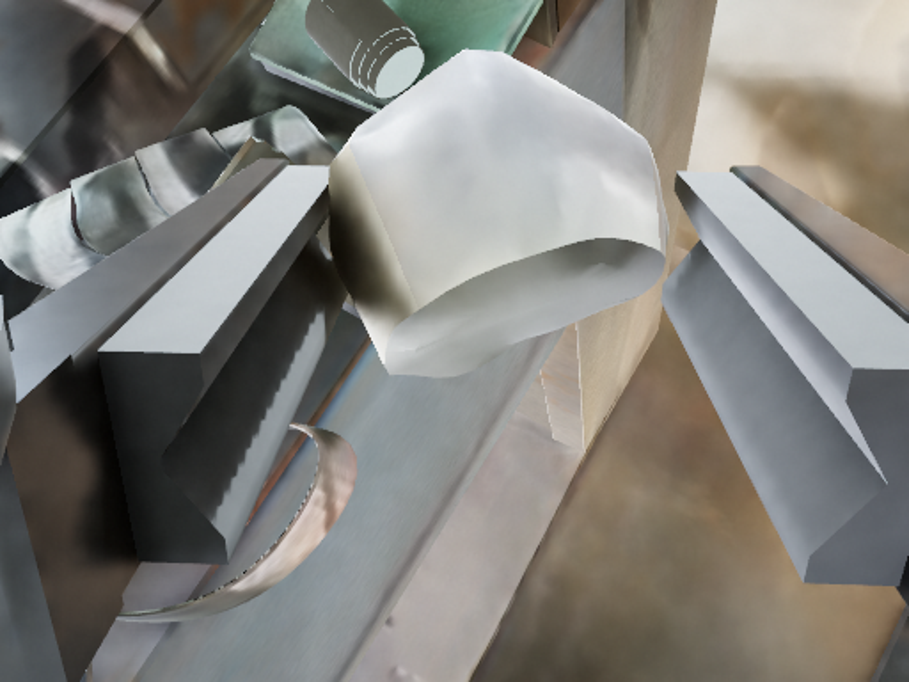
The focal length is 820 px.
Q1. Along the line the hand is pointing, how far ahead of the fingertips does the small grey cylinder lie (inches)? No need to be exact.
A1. About 9 inches.

